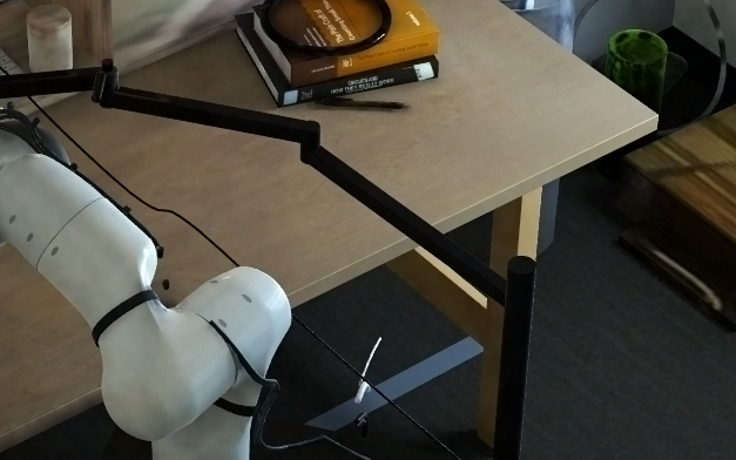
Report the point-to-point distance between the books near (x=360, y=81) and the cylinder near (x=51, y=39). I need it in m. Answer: 0.46
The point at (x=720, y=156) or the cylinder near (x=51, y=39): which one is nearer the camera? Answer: cylinder near (x=51, y=39)
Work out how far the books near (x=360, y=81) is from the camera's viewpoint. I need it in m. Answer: 3.82
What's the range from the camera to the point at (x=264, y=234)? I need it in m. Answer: 3.57
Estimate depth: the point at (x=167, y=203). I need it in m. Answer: 3.62
